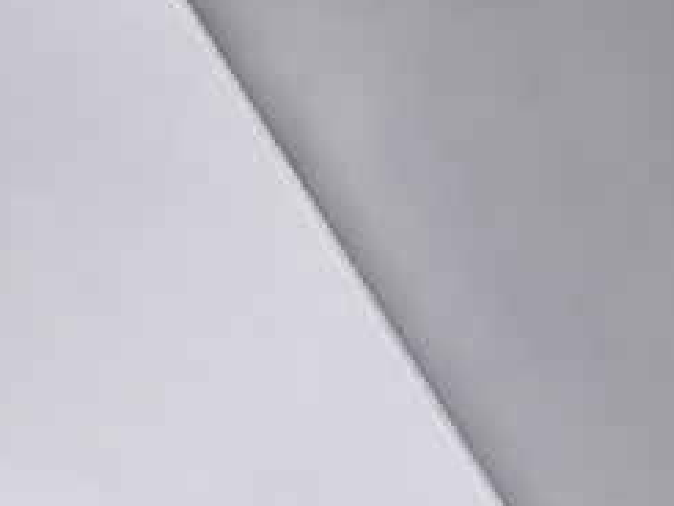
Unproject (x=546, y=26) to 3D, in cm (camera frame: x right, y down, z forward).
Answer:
(7.2, -7.8, 68.7)

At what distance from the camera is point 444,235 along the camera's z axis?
0.83 meters

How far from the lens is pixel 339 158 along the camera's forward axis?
0.89 m

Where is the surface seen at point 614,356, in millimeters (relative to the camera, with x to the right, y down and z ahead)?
(103, 38, 747)

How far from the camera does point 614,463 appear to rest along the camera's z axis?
2.577 feet

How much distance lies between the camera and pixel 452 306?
2.801ft

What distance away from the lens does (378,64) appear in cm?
81.4

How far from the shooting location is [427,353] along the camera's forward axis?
2.949ft

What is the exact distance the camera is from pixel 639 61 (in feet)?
2.12

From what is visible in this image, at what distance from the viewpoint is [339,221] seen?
0.92 m

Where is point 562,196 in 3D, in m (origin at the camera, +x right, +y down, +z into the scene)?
(0.082, -0.021, 0.729)

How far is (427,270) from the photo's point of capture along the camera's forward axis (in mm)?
860
